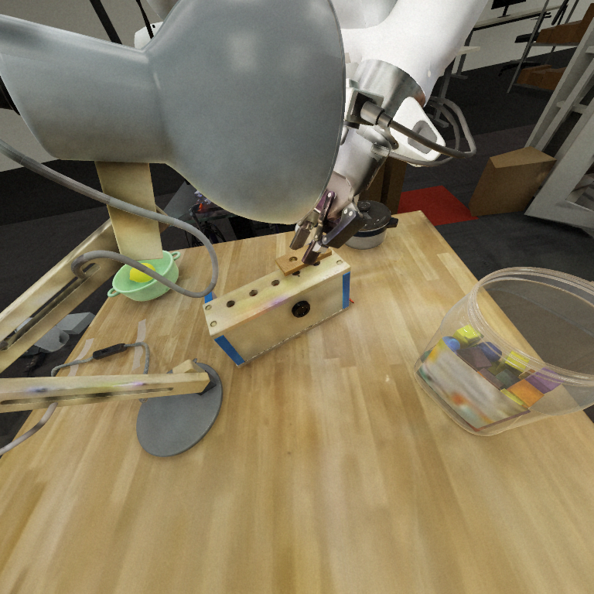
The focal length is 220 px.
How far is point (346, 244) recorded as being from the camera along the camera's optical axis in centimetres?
57.8

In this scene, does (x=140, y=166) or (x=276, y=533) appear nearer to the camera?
(x=140, y=166)

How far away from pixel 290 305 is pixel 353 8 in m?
0.333

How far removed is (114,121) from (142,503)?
44.1 cm

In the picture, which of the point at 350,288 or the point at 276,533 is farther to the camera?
the point at 350,288

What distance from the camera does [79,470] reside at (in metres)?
0.342

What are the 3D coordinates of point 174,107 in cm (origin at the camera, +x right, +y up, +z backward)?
(-6.7, 10.4, -12.0)

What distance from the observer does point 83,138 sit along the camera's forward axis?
0.375 ft

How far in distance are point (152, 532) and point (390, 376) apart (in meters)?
0.390

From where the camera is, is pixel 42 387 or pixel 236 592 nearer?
pixel 42 387

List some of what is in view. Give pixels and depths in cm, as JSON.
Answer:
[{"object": "grey pot", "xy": [366, 244], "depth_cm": 54.6}, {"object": "small wooden plate", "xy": [292, 267], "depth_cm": 34.1}, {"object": "clear jar", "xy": [493, 350], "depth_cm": 19.8}]

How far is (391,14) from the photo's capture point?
8.08 inches

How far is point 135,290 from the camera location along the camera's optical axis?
517mm

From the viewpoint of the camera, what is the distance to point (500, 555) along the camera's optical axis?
0.229 metres

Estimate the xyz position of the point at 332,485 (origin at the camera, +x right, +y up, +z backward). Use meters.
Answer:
(0.046, -0.246, -0.285)

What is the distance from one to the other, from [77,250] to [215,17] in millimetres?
183

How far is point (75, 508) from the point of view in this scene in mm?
312

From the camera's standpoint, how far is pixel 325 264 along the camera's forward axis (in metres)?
0.376
